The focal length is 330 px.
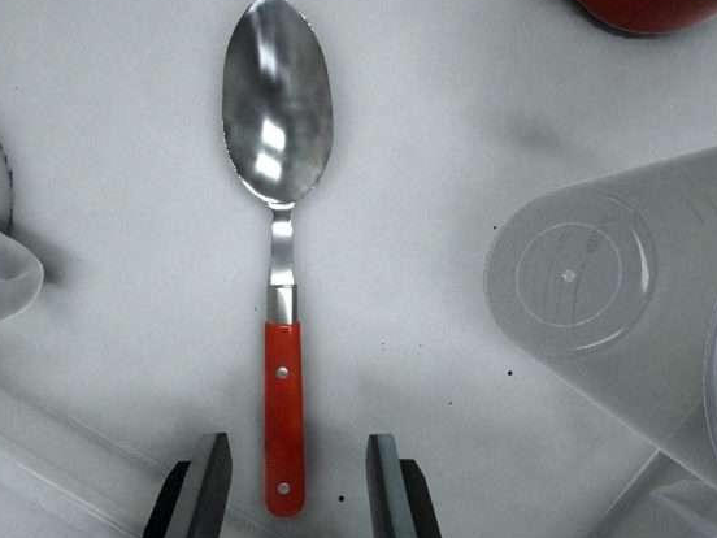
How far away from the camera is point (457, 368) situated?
148 millimetres

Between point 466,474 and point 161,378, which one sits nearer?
point 161,378

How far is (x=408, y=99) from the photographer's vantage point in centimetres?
13.3

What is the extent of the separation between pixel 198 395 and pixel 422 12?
176mm

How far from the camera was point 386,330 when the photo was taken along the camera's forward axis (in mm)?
142

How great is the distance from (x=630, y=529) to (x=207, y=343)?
195mm

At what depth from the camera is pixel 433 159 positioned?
137 mm

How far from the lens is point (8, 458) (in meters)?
0.104

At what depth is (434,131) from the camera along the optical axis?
136 millimetres

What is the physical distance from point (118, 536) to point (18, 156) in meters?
0.149

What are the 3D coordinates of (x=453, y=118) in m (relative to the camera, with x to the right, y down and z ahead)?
(0.035, -0.058, 0.136)

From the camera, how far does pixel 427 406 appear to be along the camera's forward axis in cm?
14.9

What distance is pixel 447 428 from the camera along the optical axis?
151 mm

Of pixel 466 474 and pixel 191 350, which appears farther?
pixel 466 474

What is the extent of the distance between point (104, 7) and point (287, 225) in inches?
4.14

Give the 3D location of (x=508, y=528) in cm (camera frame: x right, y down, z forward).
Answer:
(6.5, 11.7, 16.0)
